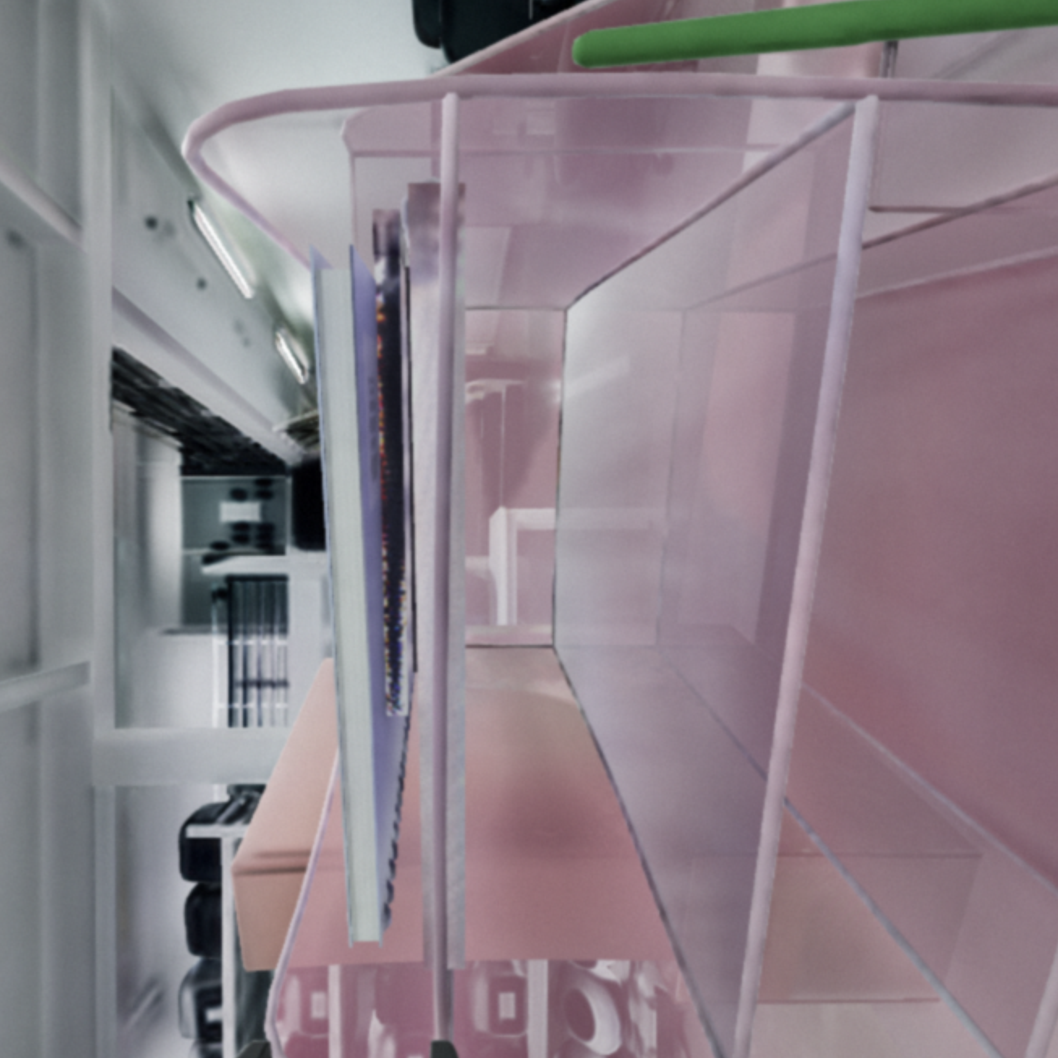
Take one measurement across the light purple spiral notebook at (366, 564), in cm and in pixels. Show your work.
Physical size ≈ 17.9 cm
Edges: (349, 255), (388, 928)
Size in pixels = √((388 - 349)² + (928 - 255)²) = 674 px
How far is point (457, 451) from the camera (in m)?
0.139
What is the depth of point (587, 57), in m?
0.216
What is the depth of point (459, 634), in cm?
15.0
